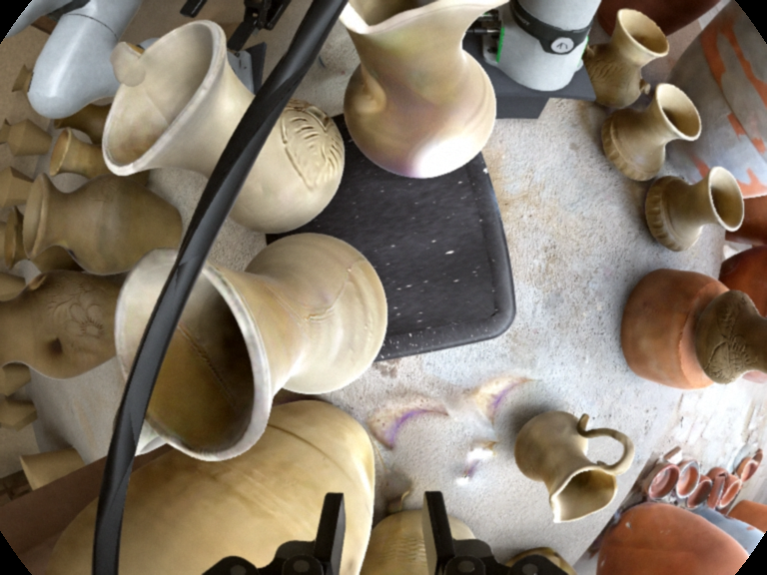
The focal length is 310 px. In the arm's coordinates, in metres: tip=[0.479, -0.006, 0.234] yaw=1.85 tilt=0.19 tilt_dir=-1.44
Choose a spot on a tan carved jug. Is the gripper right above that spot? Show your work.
Tan carved jug: pixel (189, 82)
Where the gripper would land: (425, 352)
Error right in the picture ≈ -0.181 m
Error up in the picture ≈ 0.263 m
Picture right, in the arm's axes = (cos(yaw), sin(yaw)) = (cos(1.85), sin(1.85)) = (-0.276, 0.961)
Picture up, in the arm's axes = (-sin(yaw), cos(yaw)) = (-0.961, -0.276)
Move = error right × picture right + error up × picture up = -0.181 × (-0.276, 0.961) + 0.263 × (-0.961, -0.276) = (-0.203, -0.247) m
New position = tip + move = (0.479, -0.006) + (-0.203, -0.247) = (0.276, -0.253) m
Length of the move = √((-0.203)² + (-0.247)²) = 0.320 m
Lined up (within 0.02 m)? 0.320 ≥ 0.02, so no
